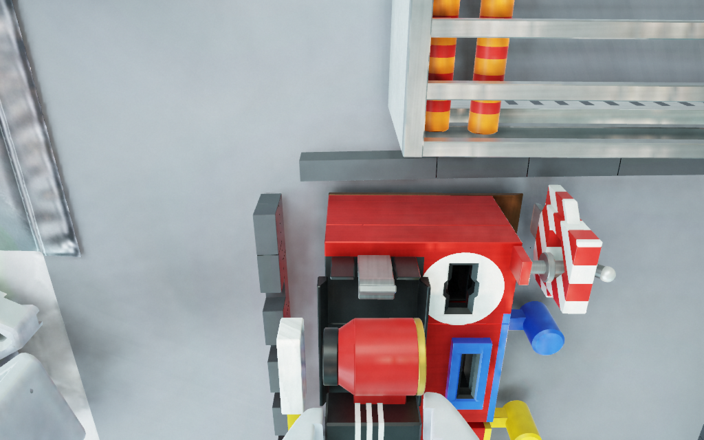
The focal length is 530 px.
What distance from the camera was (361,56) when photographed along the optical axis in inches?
6.98

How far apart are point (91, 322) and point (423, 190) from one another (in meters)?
0.149

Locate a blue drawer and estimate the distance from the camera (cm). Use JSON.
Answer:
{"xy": [542, 326], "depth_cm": 19.4}

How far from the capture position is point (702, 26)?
0.120 m

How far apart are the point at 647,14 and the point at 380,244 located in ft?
0.380

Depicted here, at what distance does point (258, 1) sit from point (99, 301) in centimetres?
13.7

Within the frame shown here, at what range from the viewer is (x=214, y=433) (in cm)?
25.1

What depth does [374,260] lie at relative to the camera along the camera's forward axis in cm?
15.7

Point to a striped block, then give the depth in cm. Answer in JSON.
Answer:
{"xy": [559, 236], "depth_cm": 15.8}

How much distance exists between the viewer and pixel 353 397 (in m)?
0.144

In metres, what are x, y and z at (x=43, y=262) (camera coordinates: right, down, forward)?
(-0.124, 0.017, 0.212)

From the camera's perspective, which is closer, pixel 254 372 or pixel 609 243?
pixel 609 243

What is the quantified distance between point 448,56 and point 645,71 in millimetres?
88

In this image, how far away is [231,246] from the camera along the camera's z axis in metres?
0.208

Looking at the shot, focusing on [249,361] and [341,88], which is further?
[249,361]

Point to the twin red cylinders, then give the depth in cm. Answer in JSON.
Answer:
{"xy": [358, 361], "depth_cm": 13.1}

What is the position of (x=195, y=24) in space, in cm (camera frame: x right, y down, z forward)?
(-5.1, -6.4, 17.3)

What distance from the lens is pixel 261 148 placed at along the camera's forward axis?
19.1 cm

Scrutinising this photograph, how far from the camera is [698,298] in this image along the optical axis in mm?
220

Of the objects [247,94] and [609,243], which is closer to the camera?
[247,94]

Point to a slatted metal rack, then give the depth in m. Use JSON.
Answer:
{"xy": [536, 130], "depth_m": 0.146}
